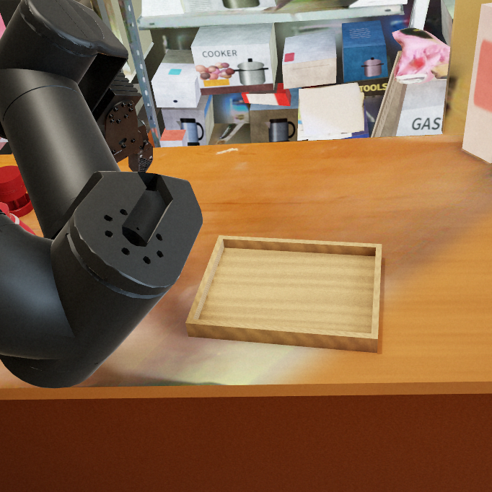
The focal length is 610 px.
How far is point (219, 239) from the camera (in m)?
0.90
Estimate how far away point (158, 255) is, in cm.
38.8
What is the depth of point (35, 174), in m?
0.47
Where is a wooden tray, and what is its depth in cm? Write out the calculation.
Location: (234, 330)
Endpoints: (186, 326), (370, 343)
Span in the image = sqrt((370 - 186)^2 + (343 - 326)^2) = 185 px
Physical span ≈ 23.1 cm
Distance from the camera = focal length * physical span / span in the image = 610 * 23.1 / 185 = 76.2 cm
